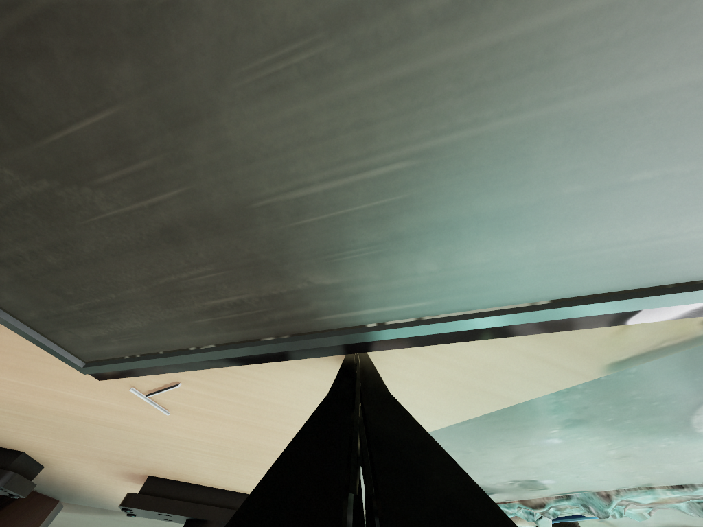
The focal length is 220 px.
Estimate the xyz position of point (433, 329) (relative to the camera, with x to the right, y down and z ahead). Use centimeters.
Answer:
(2.5, 2.0, 6.6)

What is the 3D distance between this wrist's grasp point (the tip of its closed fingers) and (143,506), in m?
0.331

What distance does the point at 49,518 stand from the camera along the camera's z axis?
0.401 m

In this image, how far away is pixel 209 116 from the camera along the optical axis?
4.1 cm

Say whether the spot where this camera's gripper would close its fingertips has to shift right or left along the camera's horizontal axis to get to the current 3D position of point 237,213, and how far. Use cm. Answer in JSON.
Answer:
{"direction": "left", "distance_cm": 2.8}

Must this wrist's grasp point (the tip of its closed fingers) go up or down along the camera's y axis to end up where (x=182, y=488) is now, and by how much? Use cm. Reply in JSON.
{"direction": "down", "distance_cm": 21.3}

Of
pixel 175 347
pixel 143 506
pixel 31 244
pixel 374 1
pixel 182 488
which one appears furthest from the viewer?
pixel 182 488

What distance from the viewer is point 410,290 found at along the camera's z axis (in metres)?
0.061

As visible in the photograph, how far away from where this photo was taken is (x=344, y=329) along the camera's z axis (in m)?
0.071

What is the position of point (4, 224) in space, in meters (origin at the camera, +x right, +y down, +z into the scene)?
(-0.091, -0.010, 0.058)

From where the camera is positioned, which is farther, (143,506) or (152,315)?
(143,506)

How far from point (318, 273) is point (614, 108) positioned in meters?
0.064

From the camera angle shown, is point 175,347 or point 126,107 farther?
point 175,347

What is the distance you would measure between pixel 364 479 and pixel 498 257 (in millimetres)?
52

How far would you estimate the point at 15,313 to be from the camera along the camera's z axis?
79 mm

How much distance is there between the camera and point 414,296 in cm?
6.2

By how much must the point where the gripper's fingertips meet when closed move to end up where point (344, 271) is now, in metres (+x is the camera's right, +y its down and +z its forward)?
(-0.003, -0.040, -0.035)

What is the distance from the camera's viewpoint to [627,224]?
0.047m

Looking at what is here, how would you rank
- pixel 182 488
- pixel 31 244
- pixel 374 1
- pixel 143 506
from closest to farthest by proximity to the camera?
pixel 374 1 < pixel 31 244 < pixel 143 506 < pixel 182 488

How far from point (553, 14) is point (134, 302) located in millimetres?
117

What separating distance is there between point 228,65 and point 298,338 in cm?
6.9

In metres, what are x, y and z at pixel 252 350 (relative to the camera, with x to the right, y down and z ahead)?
(-0.035, 0.031, 0.078)

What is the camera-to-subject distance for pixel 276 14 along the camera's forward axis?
3.3 centimetres

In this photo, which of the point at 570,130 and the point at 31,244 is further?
the point at 31,244

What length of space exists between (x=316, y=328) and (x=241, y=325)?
26mm

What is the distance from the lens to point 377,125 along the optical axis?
4.0 centimetres

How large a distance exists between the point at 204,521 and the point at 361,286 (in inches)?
14.29
